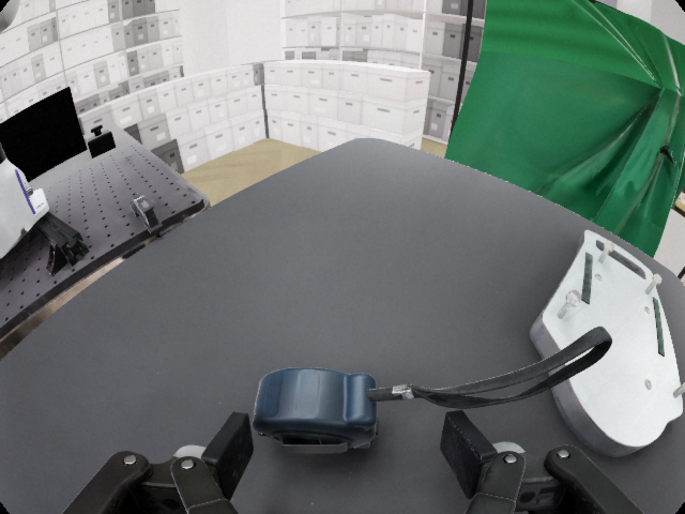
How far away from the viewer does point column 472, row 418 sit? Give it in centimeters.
15.4
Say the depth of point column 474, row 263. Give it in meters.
0.264
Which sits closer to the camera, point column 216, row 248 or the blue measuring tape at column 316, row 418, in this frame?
blue measuring tape at column 316, row 418
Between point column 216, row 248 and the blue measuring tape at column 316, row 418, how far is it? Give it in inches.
8.6
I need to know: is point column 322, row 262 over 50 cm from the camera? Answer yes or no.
no
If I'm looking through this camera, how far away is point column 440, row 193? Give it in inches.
14.5
